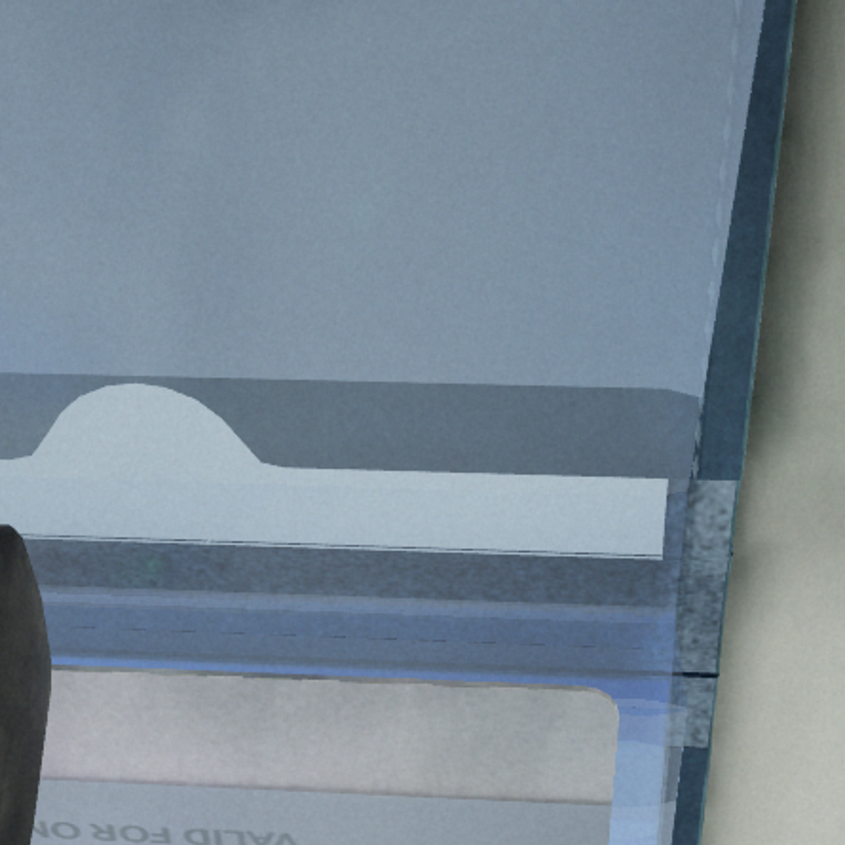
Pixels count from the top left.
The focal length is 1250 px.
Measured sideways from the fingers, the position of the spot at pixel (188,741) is 0.02 m to the left.
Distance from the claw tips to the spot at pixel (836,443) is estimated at 0.05 m.
